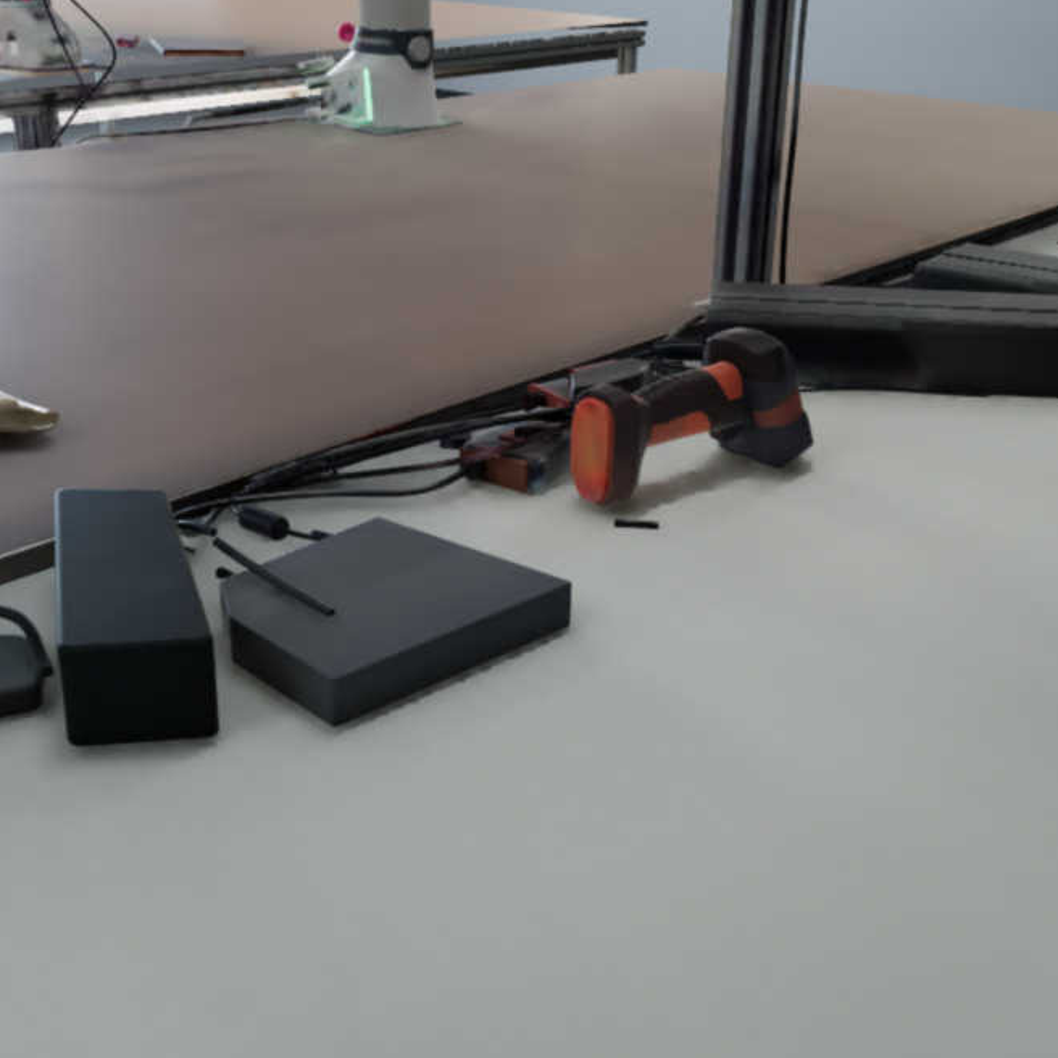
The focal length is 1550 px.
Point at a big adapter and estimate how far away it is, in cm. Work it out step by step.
Pixel: (126, 676)
Edge pixels: (54, 619), (202, 608)
Apparent size = √((202 - 54)² + (619 - 608)²) = 148 px
Physical size ≈ 7.0 cm
Distance from the camera = focal length × physical size / apparent size = 1550 × 7.0 / 148 = 73.3 cm
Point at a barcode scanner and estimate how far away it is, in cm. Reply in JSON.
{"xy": [753, 395], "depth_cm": 106.6}
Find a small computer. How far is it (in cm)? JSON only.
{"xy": [339, 665], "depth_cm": 76.3}
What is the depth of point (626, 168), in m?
2.124
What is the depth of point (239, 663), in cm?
81.4
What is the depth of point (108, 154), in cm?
211.9
